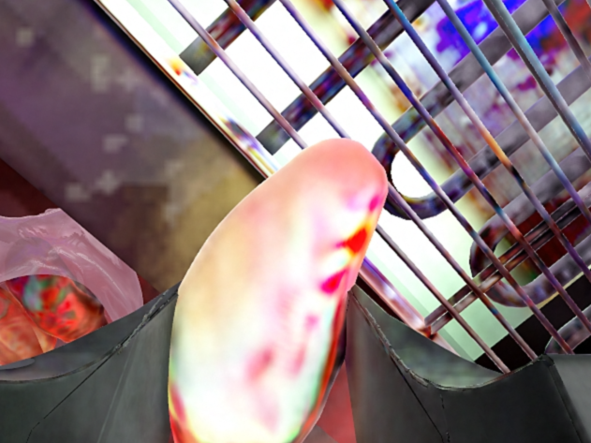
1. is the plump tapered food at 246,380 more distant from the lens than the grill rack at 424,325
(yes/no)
no
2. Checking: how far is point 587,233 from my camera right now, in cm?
44.2
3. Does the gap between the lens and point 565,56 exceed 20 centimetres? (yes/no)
yes
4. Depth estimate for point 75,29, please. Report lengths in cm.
17.6
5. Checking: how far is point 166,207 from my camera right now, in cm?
20.5
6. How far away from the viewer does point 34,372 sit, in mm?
73
